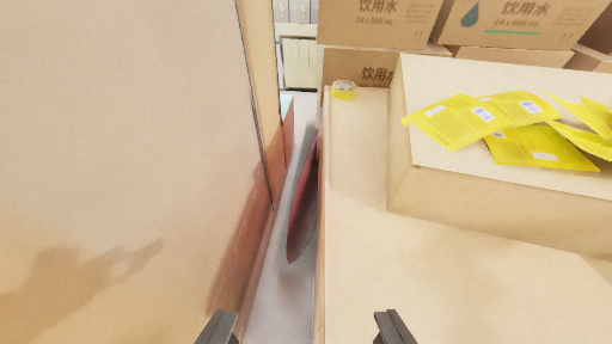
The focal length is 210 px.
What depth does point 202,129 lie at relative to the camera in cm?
47.3

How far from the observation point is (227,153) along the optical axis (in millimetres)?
608

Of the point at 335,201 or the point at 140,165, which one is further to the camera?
the point at 335,201

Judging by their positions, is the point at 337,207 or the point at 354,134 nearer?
the point at 337,207

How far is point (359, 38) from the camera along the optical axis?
0.973 metres

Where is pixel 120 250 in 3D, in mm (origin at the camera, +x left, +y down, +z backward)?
(273, 115, -304)

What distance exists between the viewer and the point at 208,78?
1.557ft

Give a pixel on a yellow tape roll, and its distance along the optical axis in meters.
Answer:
(343, 90), 0.952 meters

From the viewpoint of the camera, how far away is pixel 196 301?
0.527m

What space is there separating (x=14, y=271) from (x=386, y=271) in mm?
539

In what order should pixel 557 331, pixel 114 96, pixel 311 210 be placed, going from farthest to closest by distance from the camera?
pixel 311 210
pixel 557 331
pixel 114 96

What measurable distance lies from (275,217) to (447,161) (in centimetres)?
103.9

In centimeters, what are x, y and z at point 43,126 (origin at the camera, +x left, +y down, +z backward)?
(26.4, -4.6, -20.8)

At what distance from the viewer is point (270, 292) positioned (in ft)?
3.331

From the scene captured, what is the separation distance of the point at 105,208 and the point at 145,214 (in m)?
0.068

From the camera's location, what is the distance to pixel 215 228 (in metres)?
0.586

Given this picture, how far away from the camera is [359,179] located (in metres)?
0.638

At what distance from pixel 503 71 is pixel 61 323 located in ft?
4.253
